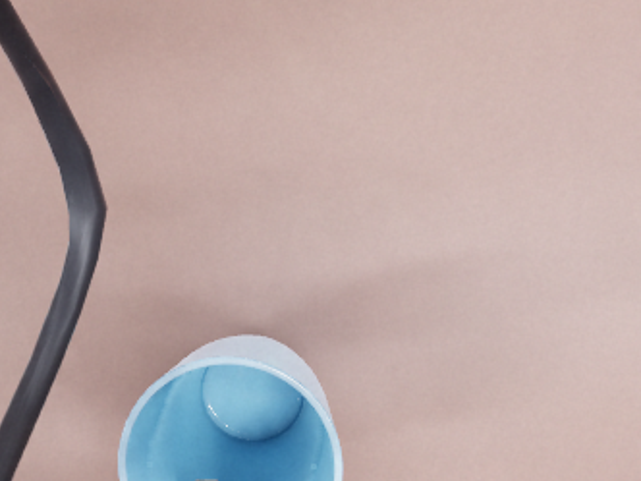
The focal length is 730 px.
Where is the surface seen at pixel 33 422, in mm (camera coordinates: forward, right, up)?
(124, -50, -32)

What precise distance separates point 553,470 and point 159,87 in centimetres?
26.7

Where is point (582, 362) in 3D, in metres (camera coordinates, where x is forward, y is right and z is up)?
(0.359, 0.126, -0.059)

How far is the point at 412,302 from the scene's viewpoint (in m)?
0.356

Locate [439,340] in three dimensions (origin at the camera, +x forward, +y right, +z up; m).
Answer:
(0.357, 0.057, -0.049)

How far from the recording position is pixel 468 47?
0.350m

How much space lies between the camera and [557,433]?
36.1 cm

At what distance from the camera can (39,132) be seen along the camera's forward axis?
1.144 feet

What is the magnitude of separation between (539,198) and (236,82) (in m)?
0.155

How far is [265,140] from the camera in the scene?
0.350 m

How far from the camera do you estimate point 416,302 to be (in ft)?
1.168

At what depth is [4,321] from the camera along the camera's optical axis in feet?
1.160

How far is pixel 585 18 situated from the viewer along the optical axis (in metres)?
0.350

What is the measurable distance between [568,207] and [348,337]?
0.122 metres

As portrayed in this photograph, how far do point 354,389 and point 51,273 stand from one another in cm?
15.9

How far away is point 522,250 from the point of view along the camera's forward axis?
355 millimetres
